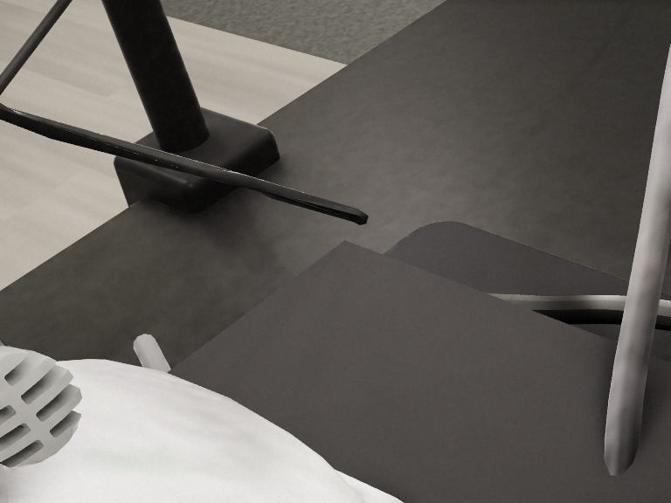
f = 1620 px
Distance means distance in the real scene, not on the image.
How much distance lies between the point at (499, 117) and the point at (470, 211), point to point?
approx. 69 mm
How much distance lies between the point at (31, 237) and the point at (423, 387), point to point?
approx. 1873 mm
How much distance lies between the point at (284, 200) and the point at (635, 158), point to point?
approx. 182 mm
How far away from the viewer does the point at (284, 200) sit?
approx. 491 mm
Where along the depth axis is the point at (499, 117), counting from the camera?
approx. 666 mm
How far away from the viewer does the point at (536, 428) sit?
approx. 400 mm
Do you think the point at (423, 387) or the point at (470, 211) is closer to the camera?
the point at (423, 387)
